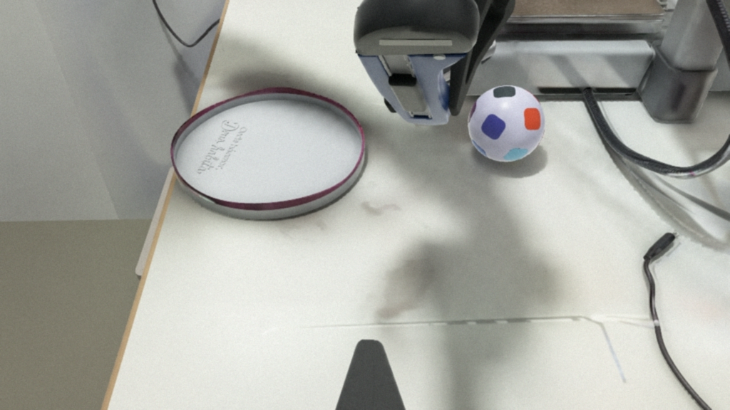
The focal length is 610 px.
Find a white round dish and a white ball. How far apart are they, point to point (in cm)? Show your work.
White round dish: pixel (235, 137), depth ≈ 58.4 cm
White ball: pixel (515, 112), depth ≈ 51.6 cm
Offset across the image ≈ 25.0 cm
Depth offset = 58.4 − 51.6 = 6.8 cm
Total distance = √(offset across the image² + depth offset²) = √(25.0² + 6.8²) = 25.9 cm
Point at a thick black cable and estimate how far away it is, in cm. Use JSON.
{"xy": [629, 156], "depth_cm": 52.5}
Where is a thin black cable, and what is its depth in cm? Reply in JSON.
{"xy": [656, 251], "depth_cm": 47.5}
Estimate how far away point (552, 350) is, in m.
0.418
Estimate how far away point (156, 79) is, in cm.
129.6
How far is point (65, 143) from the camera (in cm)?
140.4
